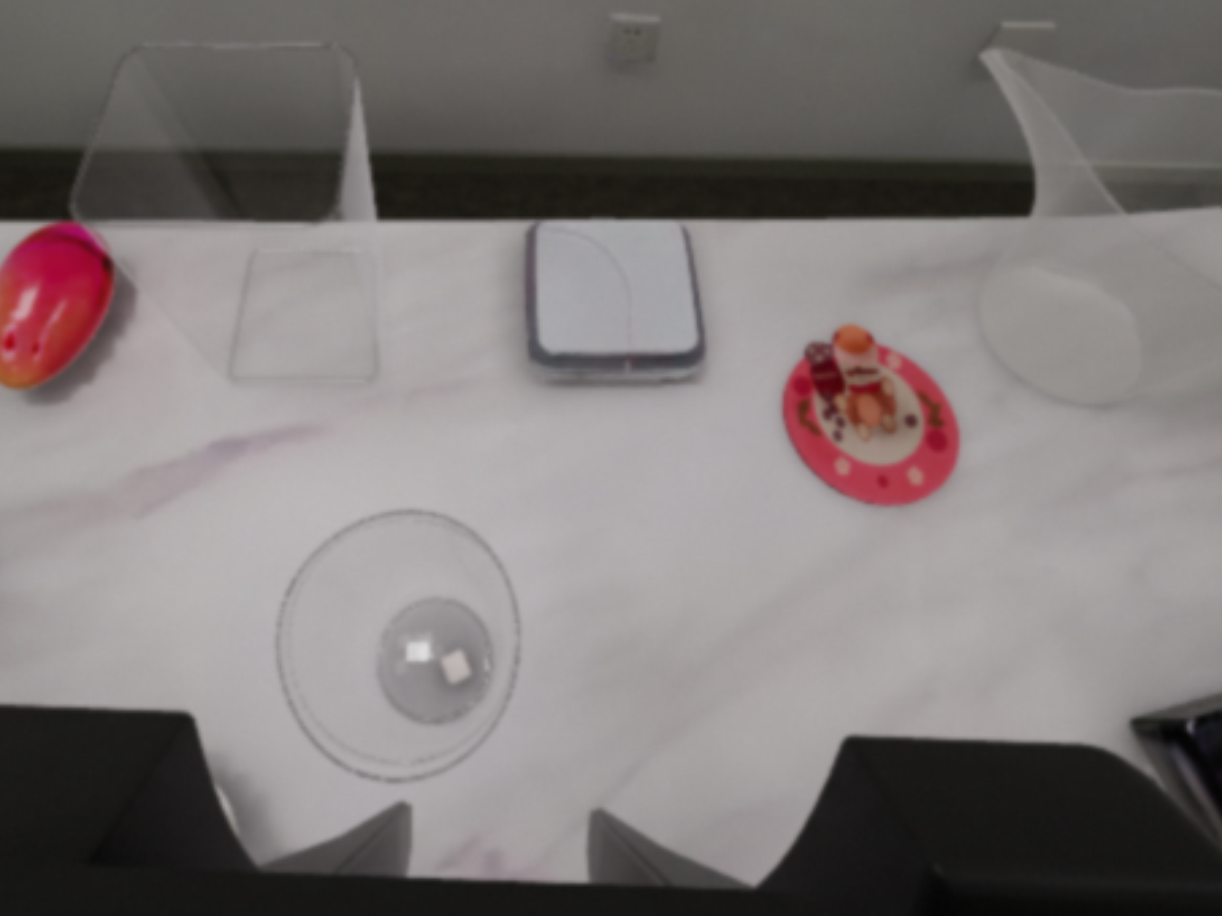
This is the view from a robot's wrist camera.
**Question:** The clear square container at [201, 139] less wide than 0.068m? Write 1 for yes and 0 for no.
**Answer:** 0

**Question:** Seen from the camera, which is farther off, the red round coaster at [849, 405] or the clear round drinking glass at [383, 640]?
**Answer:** red round coaster

